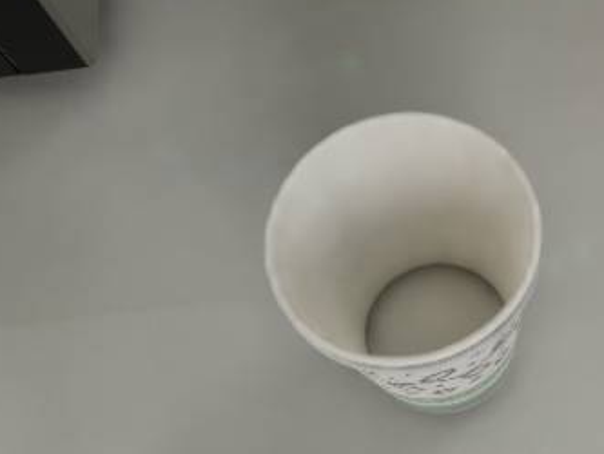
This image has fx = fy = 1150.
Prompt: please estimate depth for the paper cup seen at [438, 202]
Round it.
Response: 43 centimeters

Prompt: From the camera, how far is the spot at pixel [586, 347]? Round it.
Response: 47 centimeters

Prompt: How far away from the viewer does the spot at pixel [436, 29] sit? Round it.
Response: 54 centimeters

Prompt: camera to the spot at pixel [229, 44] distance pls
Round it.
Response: 56 centimeters

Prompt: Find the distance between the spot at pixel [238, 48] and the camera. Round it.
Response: 56 centimeters

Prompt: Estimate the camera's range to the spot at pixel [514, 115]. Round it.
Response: 51 centimeters

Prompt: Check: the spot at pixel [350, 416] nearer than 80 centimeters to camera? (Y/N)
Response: Y

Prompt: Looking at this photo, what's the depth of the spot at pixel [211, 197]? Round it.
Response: 53 centimeters

